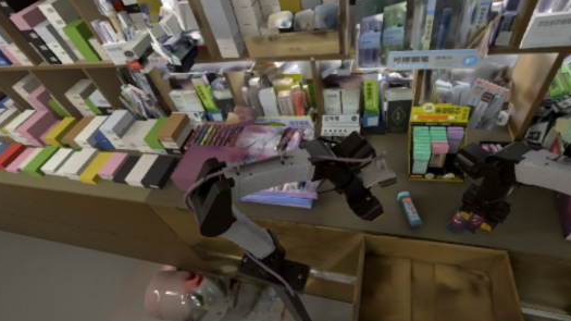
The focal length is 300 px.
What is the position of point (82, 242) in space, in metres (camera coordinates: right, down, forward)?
(-1.317, 0.528, 1.951)

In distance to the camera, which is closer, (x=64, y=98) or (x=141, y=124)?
(x=141, y=124)

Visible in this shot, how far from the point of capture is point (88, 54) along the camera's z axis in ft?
4.034

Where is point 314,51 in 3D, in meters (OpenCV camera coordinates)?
(0.094, -0.346, 0.943)

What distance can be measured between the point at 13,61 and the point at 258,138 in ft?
4.090

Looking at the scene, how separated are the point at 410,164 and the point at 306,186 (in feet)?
1.173

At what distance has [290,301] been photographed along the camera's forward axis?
1.017 m

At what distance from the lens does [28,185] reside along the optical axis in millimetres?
1370

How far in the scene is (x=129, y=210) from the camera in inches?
50.39

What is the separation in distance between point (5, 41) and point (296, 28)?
4.366 feet

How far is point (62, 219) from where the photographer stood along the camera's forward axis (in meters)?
1.652

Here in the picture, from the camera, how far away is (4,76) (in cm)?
157.1

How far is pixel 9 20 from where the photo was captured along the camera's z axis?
1238 mm

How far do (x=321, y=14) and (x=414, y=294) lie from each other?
0.869 m

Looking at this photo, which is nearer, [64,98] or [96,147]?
[96,147]

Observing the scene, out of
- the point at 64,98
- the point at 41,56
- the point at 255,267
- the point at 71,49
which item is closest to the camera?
the point at 255,267

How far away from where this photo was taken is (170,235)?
1399 millimetres
